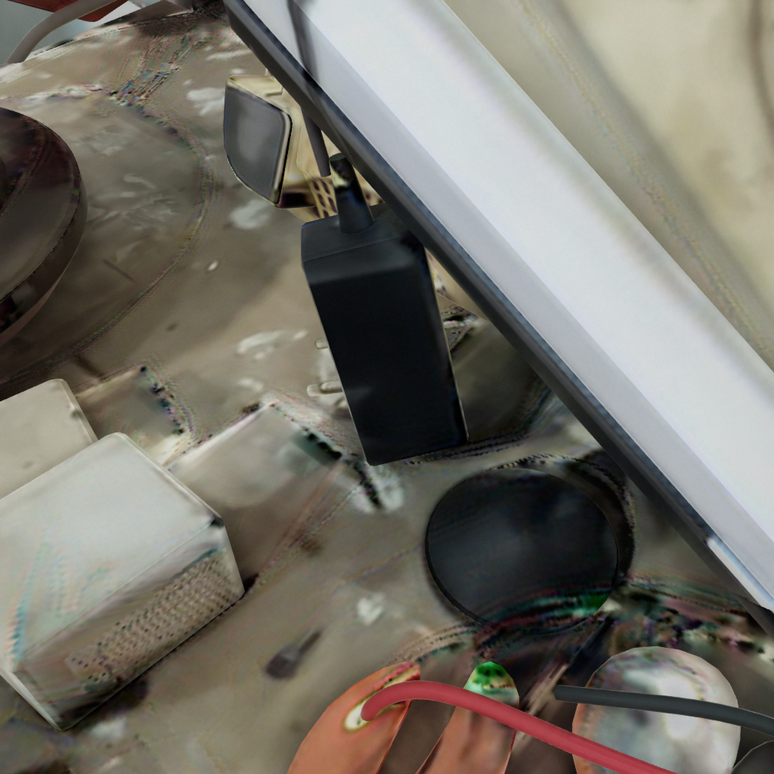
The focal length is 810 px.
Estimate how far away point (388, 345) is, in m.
0.23
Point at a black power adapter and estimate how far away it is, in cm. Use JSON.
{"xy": [395, 353], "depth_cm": 23.4}
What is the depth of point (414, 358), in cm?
23.6
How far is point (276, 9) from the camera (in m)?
0.18
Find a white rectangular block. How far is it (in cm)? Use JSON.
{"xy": [69, 586], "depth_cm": 20.3}
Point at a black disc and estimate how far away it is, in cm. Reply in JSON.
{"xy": [554, 565], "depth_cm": 23.7}
